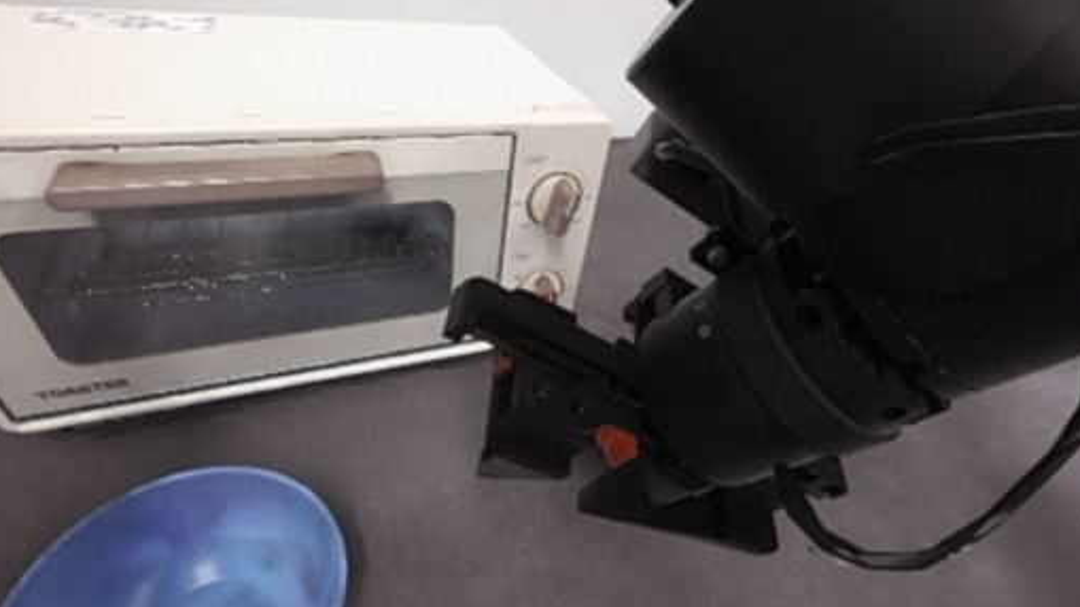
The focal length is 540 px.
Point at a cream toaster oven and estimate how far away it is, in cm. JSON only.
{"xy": [251, 153], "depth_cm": 26.3}
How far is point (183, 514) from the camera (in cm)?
28.3
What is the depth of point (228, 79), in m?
0.29
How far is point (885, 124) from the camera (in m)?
0.08
